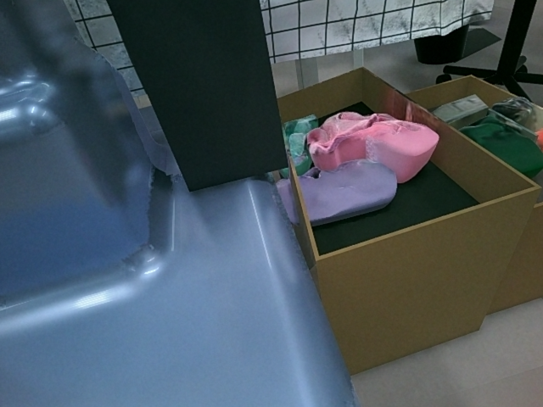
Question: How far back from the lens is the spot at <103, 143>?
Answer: Roughly 330 mm.

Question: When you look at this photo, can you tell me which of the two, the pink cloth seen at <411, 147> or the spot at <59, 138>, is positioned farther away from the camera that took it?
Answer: The pink cloth seen at <411, 147> is deeper.

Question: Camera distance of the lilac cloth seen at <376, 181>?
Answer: Close to 518 mm.

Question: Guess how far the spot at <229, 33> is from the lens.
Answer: That's 344 mm.

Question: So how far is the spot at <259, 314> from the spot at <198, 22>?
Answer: It comes to 288 mm.

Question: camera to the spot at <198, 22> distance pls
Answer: Roughly 333 mm.

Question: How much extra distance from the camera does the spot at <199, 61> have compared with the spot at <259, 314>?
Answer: 55 mm behind.

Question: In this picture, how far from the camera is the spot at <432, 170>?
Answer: That's 559 mm.

